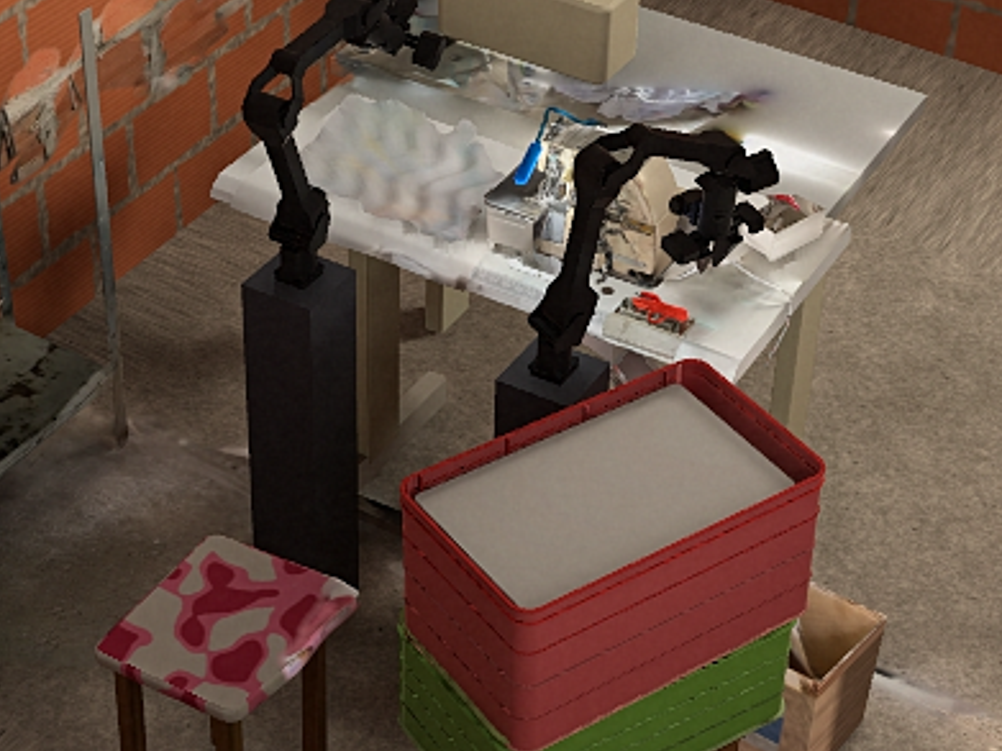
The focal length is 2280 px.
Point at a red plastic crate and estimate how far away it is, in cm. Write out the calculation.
Position in the image: (503, 577)
Endpoints: (420, 641), (804, 443)
Size in the image = sqrt((804 - 420)**2 + (641 - 443)**2) = 432 px
Real size ~ 66.9 cm
Depth = focal length * real size / size in the image = 2280 * 66.9 / 432 = 353.1 cm
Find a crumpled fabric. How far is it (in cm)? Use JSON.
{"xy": [457, 175], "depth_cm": 417.7}
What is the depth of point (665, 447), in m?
3.579
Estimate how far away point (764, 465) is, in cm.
355.9
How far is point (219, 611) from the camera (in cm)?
371.6
